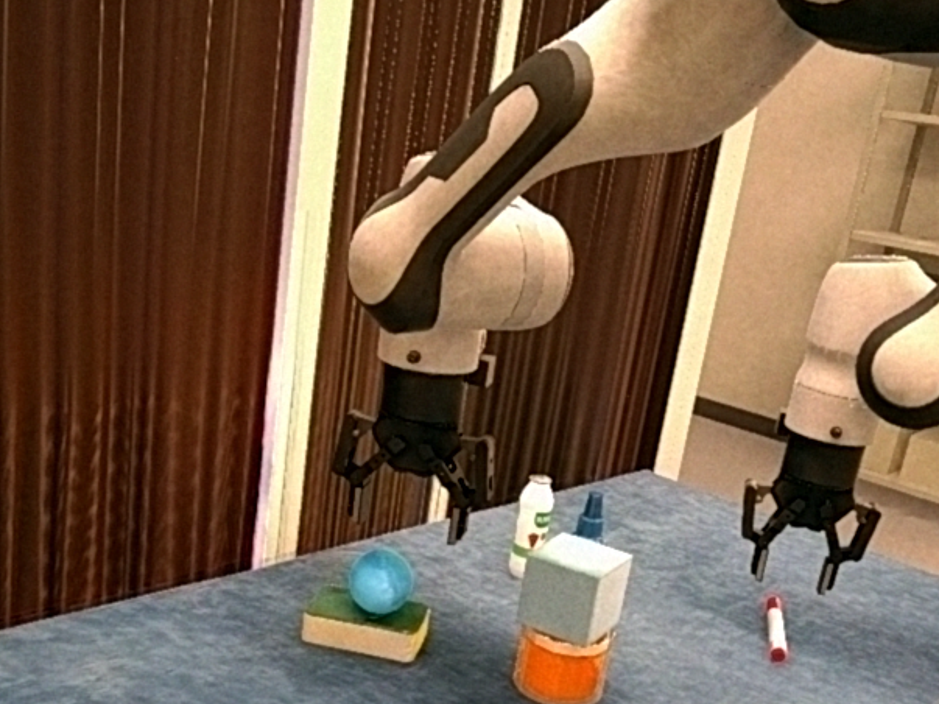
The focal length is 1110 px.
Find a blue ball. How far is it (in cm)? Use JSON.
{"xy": [382, 591], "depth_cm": 103.6}
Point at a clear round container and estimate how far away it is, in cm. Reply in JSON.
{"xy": [564, 682], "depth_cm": 99.2}
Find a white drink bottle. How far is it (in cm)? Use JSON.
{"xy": [527, 530], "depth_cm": 123.7}
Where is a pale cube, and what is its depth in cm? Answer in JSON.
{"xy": [566, 606], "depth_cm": 97.2}
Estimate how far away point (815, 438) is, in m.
1.084
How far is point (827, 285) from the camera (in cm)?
106.1
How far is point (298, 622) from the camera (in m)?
1.093
